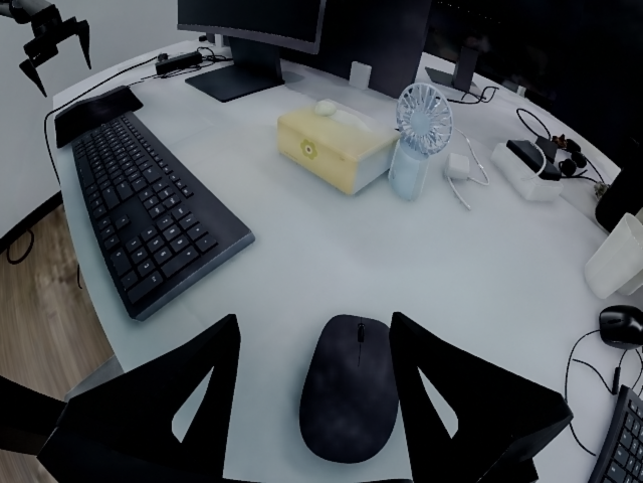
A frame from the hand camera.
Please give distance of the black keyboard near (123, 180) from the black computer mouse near (617, 326).
(A) 25.1 in
(B) 5.9 in
(C) 51.6 in
(D) 12.2 in
(A) 25.1 in
Please give distance of the small blue fan near (402, 178) from the yellow tissue box near (336, 147).
(A) 5.5 in
(B) 3.2 in
(B) 3.2 in
Please give distance of the spot at pixel (235, 342) from the grey computer mouse near (347, 387).
(A) 1.9 in
(B) 3.5 in
(B) 3.5 in
Please give distance of the spot at pixel (430, 478) from the spot at pixel (518, 41).
(A) 23.4 in
(B) 32.9 in
(C) 16.7 in
(B) 32.9 in
